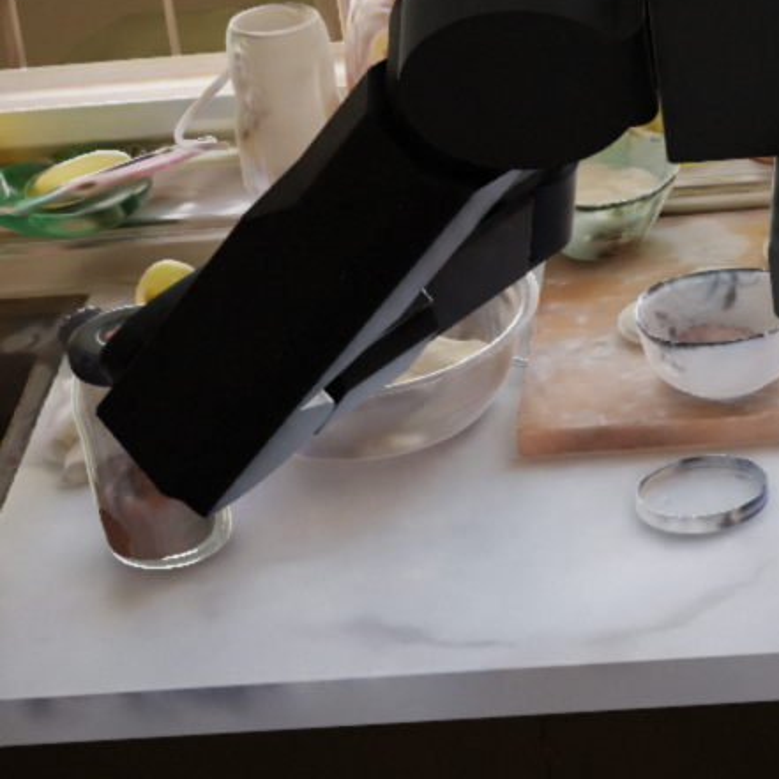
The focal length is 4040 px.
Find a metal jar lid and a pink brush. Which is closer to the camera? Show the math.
Metal jar lid: at (710, 500), depth ≈ 258.6 cm
Pink brush: at (145, 168), depth ≈ 300.5 cm
Depths: 258.6 < 300.5
Answer: metal jar lid
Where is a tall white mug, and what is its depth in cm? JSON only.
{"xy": [297, 89], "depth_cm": 296.4}
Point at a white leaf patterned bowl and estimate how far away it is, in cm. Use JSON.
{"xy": [719, 371], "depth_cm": 263.4}
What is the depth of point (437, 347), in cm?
275.0
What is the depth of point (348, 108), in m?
2.065
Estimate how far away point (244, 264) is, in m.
2.137
